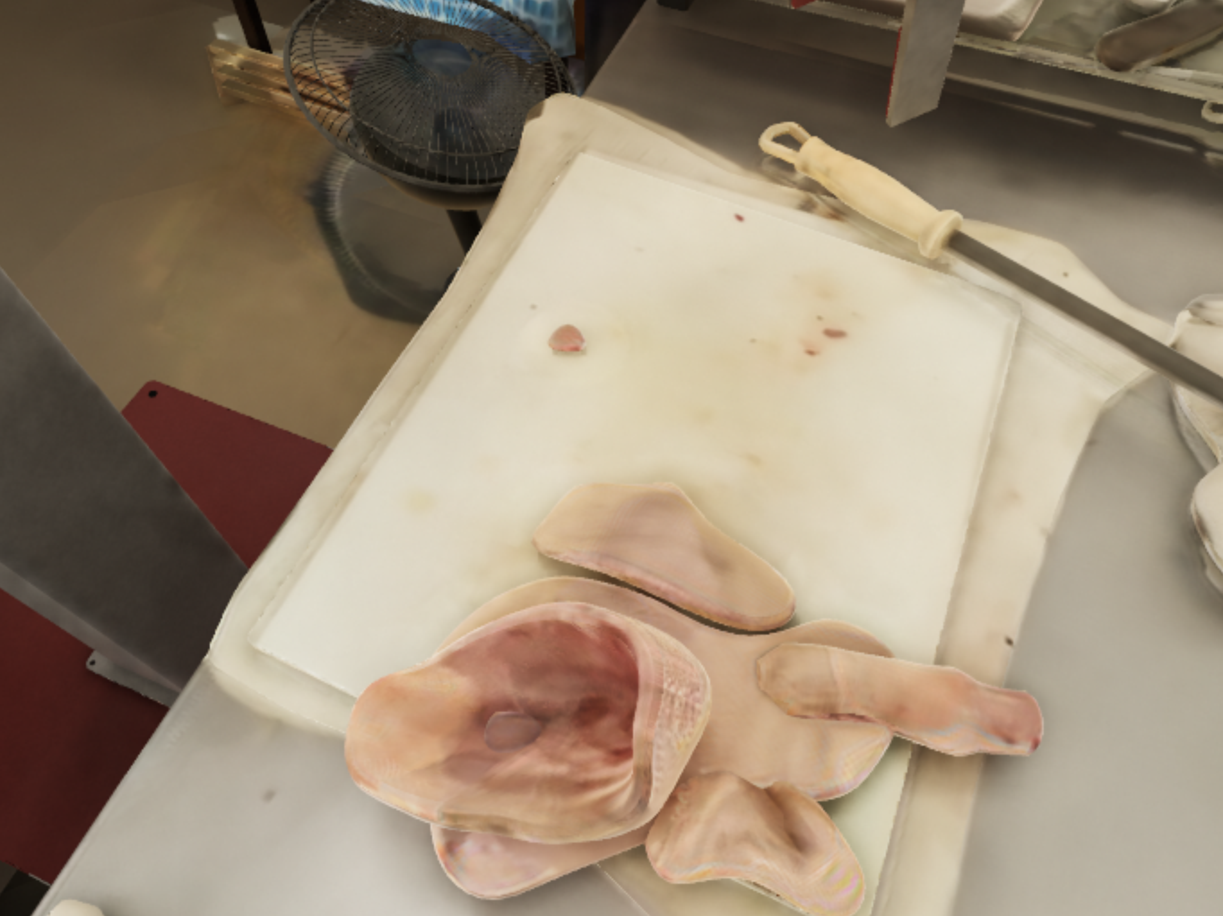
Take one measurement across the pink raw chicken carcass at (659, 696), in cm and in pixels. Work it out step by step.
Physical span ≈ 21.7 cm
Edges: (360, 788), (870, 632)
Span in the image = sqrt((870 - 360)^2 + (788 - 632)^2) = 533 px
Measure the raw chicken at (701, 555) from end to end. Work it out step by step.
Physical span ≈ 11.3 cm
Edges: (560, 500), (794, 591)
Span in the image = sqrt((794 - 560)^2 + (591 - 500)^2) = 251 px
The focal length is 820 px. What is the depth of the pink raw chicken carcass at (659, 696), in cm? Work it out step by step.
Depth = focal length * physical span / span in the image = 820 * 21.7 / 533 = 33.4 cm
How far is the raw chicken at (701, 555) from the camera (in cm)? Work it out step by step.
Depth = focal length * physical span / span in the image = 820 * 11.3 / 251 = 36.9 cm
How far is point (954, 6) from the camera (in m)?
0.313
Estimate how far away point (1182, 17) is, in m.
0.504
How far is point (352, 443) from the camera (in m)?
0.424
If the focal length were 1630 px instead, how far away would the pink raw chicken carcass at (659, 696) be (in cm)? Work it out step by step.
Depth = focal length * physical span / span in the image = 1630 * 21.7 / 533 = 66.4 cm
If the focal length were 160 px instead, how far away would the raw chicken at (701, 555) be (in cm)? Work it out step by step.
Depth = focal length * physical span / span in the image = 160 * 11.3 / 251 = 7.2 cm
